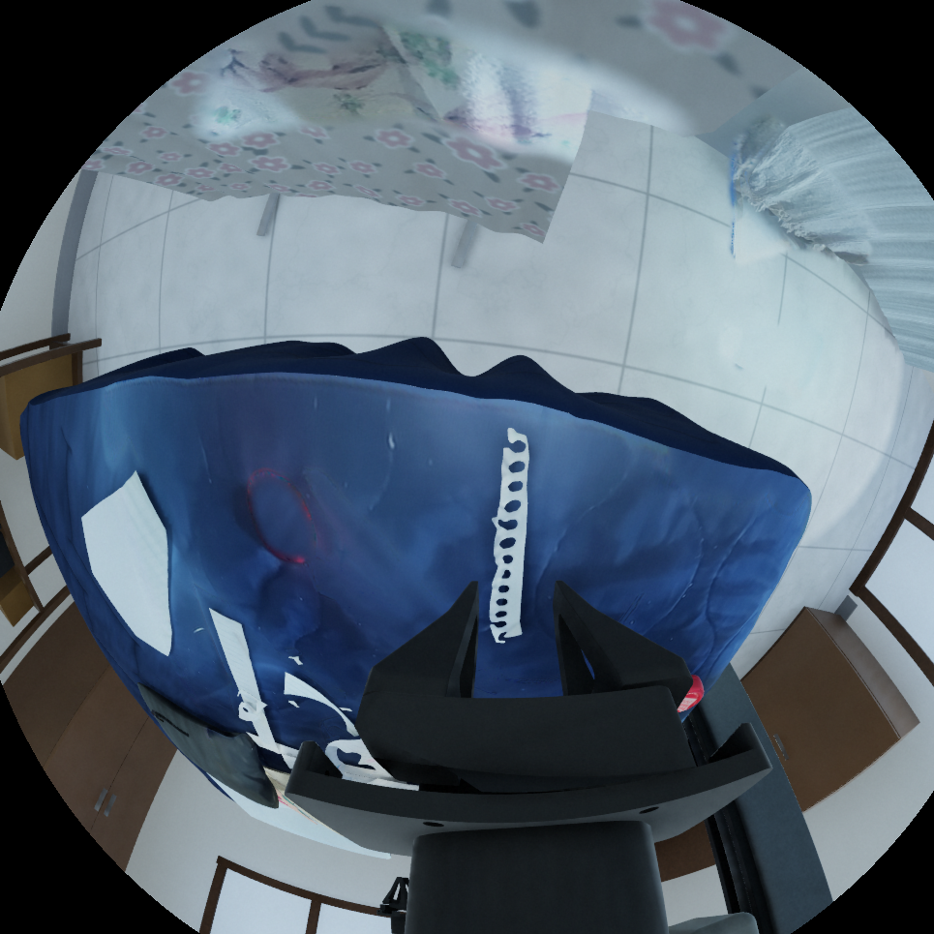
how far is the short perforated strip at x=521, y=533 away from the gripper tips
[mm]
Answer: The distance separating the short perforated strip at x=521, y=533 from the fingertips is 29 millimeters.
Would the hand remain short of the spot at x=205, y=559 following a 60 millimeters forward move along its axis?
Answer: No.
What's the image-vertical offset of the white paper offcut at x=121, y=529 from the gripper's line in the wrist camera? [mm]
Answer: In tool coordinates, the vertical delta from the gripper's pointing axis to the white paper offcut at x=121, y=529 is 5 millimeters up.
The spot at x=375, y=645 is the target. How far do I shift sideways and vertically to align? [mm]
Answer: The planar move that aligns the end effector with the spot at x=375, y=645 is 84 millimeters left and 71 millimeters down.
Looking at the gripper, is the white paper offcut at x=121, y=529 off to its left or its right?
Answer: To reach the white paper offcut at x=121, y=529, the hand has to go left.
